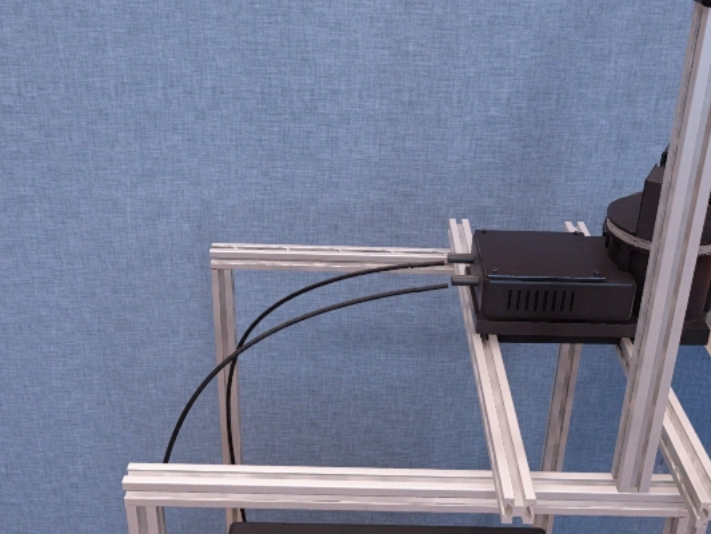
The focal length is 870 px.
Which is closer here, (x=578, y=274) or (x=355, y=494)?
(x=355, y=494)

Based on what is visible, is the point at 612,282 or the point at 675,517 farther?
the point at 612,282

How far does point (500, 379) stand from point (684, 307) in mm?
173

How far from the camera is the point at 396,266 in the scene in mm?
736

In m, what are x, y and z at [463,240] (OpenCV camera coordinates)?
(0.108, -0.026, 0.866)

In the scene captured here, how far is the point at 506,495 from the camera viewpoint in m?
0.528

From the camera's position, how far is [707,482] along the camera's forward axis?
0.549 m

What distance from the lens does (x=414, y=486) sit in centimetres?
56.4

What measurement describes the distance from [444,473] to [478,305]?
17.3 centimetres

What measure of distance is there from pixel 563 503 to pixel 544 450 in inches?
16.81

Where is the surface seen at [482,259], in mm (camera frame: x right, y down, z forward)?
(102, -6, 697)

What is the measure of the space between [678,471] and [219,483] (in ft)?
0.989

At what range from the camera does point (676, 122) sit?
1.518 feet

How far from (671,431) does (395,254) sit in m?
0.354

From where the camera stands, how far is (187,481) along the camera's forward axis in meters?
0.565

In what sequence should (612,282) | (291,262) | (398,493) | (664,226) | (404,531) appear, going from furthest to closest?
(291,262) > (404,531) > (612,282) > (398,493) > (664,226)

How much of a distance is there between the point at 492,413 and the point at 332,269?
31.1 centimetres

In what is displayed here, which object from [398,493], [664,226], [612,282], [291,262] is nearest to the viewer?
[664,226]

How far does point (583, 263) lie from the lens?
0.691 metres

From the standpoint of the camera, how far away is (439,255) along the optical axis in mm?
867

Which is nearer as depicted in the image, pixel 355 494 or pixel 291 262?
pixel 355 494

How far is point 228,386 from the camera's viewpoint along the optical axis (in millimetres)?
823

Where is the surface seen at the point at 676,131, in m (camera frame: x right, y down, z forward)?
(0.172, -0.073, 0.464)
